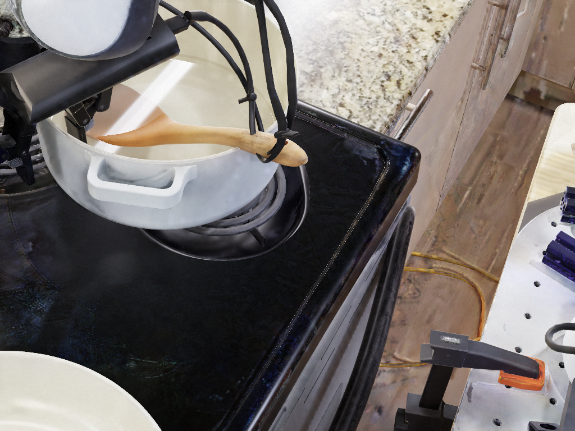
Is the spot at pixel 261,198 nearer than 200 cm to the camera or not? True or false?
true
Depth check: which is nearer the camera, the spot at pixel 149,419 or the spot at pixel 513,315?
the spot at pixel 149,419
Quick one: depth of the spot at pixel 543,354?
102.2 cm
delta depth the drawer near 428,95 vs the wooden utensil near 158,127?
33.3 cm
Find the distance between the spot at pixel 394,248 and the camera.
115.8 cm
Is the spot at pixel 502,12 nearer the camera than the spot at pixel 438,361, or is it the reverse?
the spot at pixel 438,361
